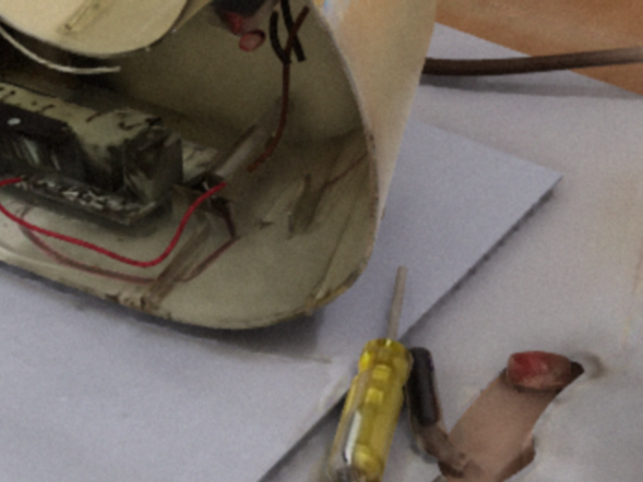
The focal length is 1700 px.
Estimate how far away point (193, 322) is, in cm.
50.9
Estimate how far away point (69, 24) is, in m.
0.537
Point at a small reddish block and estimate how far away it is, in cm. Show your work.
Pixel: (542, 364)
Opposite edges: (506, 370), (570, 370)
Span in the image = 570 - 506 = 64 px
Physical span ~ 1.8 cm
Depth = focal length * physical span / span in the image = 1700 * 1.8 / 64 = 47.8 cm
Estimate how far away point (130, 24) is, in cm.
54.0
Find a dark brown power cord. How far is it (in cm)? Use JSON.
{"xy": [549, 63], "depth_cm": 60.1}
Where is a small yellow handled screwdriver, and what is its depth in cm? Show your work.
Pixel: (364, 412)
Opposite edges: (358, 374), (402, 386)
Span in the image = sqrt((402 - 358)**2 + (386 - 374)**2) = 46 px
Physical span ~ 1.3 cm
Depth = focal length * physical span / span in the image = 1700 * 1.3 / 46 = 48.0 cm
